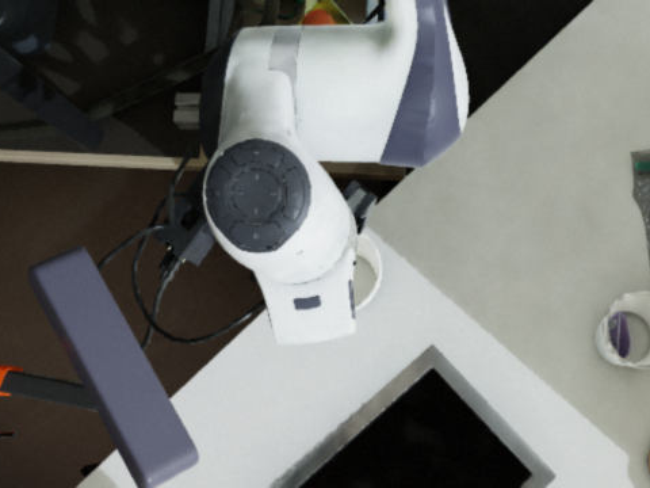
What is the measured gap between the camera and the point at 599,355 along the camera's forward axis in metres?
1.016

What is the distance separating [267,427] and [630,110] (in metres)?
0.523

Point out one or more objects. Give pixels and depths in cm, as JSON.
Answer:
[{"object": "purple packet", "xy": [615, 334], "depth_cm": 95.5}]

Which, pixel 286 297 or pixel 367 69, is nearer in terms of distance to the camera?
pixel 367 69

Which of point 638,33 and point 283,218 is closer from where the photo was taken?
point 283,218

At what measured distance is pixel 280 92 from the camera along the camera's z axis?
2.103 ft

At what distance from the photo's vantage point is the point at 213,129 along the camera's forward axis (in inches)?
26.26

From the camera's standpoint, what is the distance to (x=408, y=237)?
1.064 m

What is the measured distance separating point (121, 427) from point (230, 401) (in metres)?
0.444

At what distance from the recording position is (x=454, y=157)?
1.070m

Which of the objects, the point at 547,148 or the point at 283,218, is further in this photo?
the point at 547,148

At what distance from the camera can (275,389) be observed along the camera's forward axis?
1.060 m

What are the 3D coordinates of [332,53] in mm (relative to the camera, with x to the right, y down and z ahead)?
(5, -127, 649)

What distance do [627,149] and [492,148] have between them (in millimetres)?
144

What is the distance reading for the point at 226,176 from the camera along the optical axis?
2.008ft

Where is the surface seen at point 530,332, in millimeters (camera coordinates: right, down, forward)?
(218, 94, 1030)

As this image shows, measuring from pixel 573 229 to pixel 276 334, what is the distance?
42.8 centimetres

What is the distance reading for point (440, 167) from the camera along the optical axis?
107.1 centimetres
